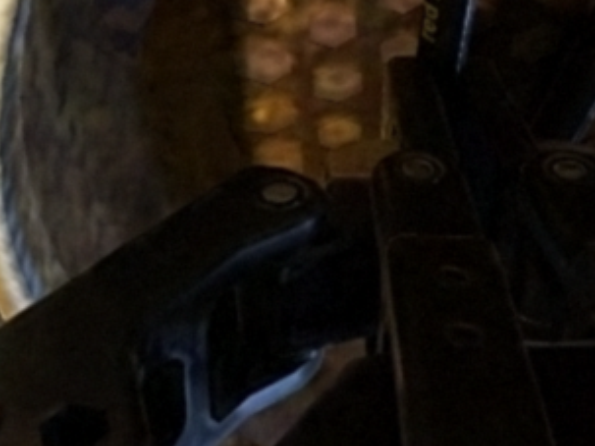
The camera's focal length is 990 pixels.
How far is pixel (34, 358) from where the picture was taken, in millimetres? Answer: 94
Can you estimate how far pixel (34, 358) is from pixel (2, 111), in millimetres? Answer: 50
How much farther into the scene does pixel (75, 28) lie than pixel (317, 223), in millimetres? Answer: 51
